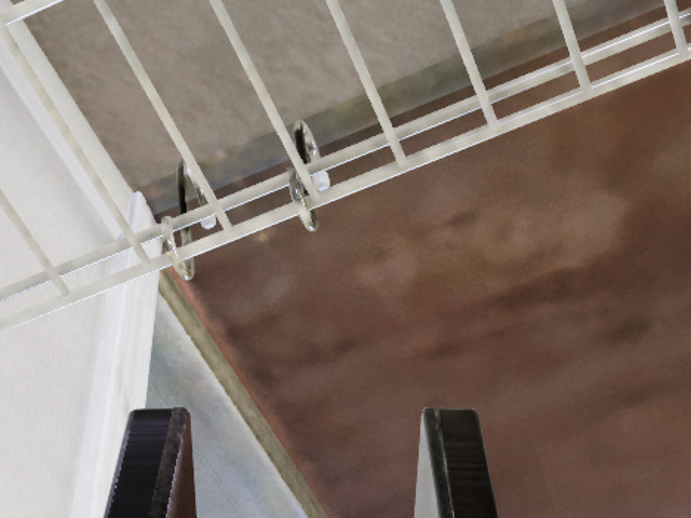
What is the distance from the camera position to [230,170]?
104.7 centimetres

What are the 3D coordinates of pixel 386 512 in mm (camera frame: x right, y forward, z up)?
(44, 1294, -272)

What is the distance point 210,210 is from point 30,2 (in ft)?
0.314

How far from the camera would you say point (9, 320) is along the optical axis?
1.349ft

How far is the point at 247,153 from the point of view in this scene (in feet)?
3.407

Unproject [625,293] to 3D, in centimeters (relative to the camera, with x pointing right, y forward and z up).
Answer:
(26.3, 115.4, -3.3)

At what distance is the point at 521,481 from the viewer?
1.281 m

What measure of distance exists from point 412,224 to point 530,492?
36.7 cm

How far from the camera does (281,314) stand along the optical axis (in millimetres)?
1142

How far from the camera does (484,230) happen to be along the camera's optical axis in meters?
1.105

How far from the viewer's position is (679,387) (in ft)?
4.009

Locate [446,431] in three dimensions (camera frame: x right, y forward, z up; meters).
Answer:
(0.012, 0.149, -0.021)

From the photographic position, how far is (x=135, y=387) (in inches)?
34.82

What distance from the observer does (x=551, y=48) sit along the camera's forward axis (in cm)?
100.7

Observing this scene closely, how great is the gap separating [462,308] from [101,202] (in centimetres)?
36.1
